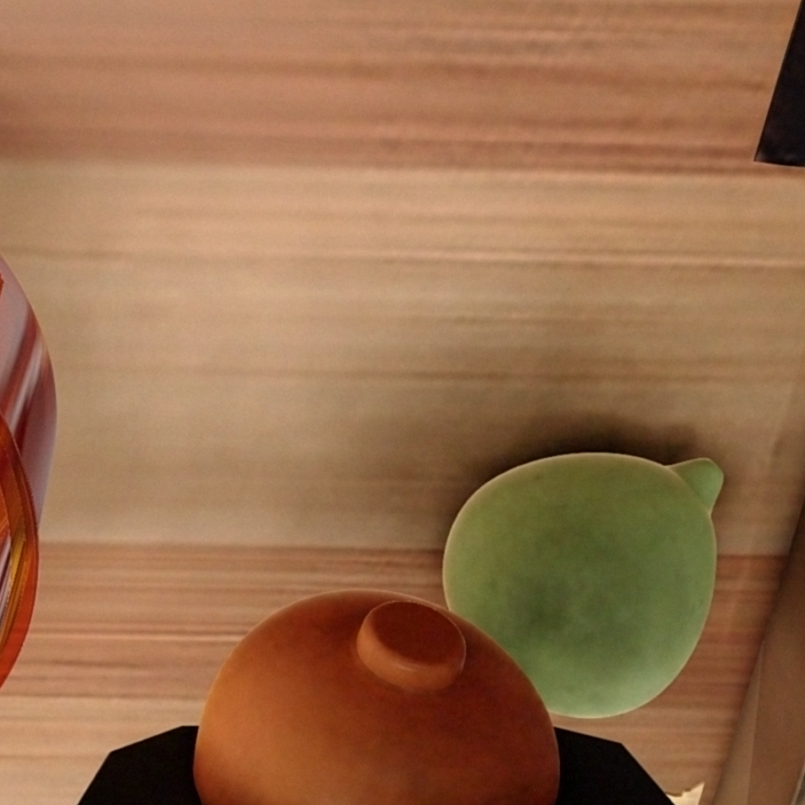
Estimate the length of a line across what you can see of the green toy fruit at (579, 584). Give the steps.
Actual size: about 3.4 cm
Edges: (442, 577), (713, 591)
Apparent size = sqrt((713 - 442)^2 + (591 - 577)^2) = 271 px
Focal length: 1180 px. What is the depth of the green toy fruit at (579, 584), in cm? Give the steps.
Distance = focal length * actual size / apparent size = 1180 * 3.4 / 271 = 14.8 cm
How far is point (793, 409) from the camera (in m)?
0.17
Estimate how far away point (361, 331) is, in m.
0.16
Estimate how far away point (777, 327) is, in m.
0.16
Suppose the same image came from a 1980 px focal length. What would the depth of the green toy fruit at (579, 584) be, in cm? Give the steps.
Distance = focal length * actual size / apparent size = 1980 * 3.4 / 271 = 24.8 cm
